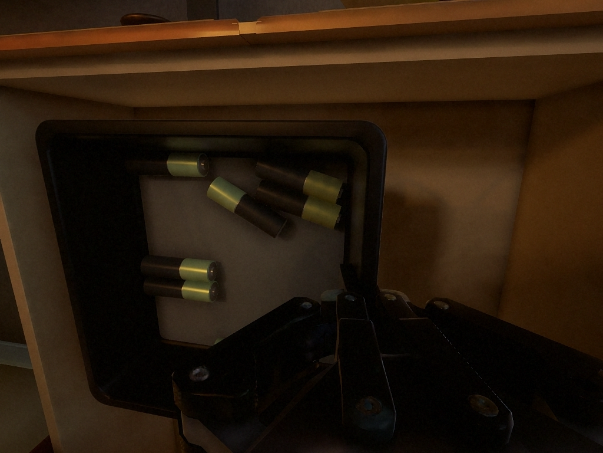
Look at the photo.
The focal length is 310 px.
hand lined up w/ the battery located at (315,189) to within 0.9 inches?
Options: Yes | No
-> No
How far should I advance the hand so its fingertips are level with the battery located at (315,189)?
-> 0.3 inches.
